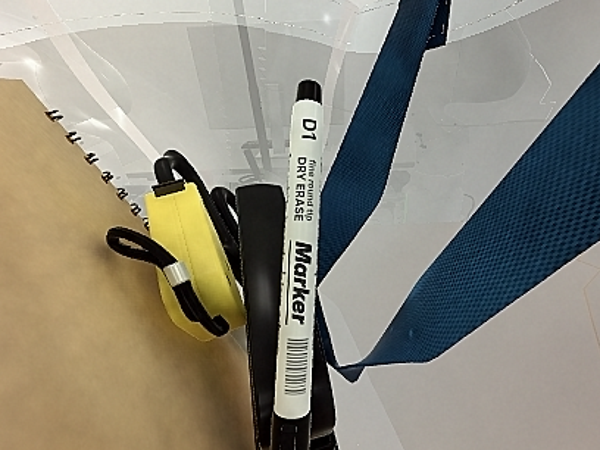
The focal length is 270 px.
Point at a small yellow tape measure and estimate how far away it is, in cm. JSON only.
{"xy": [206, 299], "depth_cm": 8.9}
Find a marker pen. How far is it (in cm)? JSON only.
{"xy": [291, 284], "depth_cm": 7.8}
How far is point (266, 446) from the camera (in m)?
0.088
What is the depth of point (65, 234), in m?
0.073
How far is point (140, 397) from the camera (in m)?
0.066
